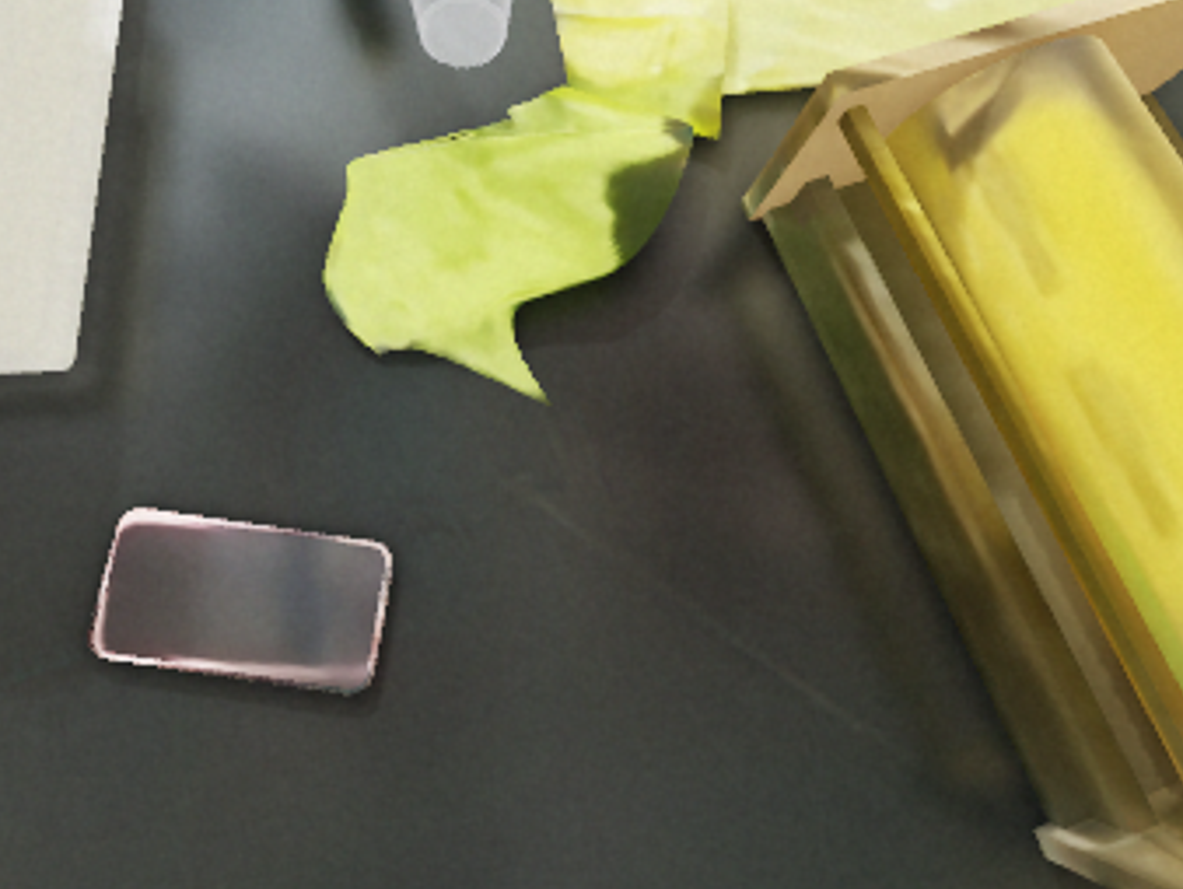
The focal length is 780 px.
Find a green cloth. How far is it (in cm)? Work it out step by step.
Location: (495, 218)
Opposite edges: (350, 181), (622, 264)
Apparent span = sqrt((622 - 350)^2 + (264 - 181)^2) = 284 px
Actual span ≈ 18.8 cm
Depth = focal length * actual span / apparent span = 780 * 18.8 / 284 = 51.6 cm
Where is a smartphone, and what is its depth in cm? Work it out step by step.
Location: (288, 596)
Opposite edges: (105, 580), (380, 620)
Apparent span = sqrt((380 - 105)^2 + (620 - 580)^2) = 278 px
Actual span ≈ 15.5 cm
Depth = focal length * actual span / apparent span = 780 * 15.5 / 278 = 43.5 cm
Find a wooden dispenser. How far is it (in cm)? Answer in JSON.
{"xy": [841, 176], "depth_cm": 49.5}
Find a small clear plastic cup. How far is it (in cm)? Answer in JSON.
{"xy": [470, 12], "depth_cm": 48.7}
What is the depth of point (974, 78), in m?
0.41
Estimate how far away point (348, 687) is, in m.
0.42
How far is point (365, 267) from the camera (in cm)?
49.7
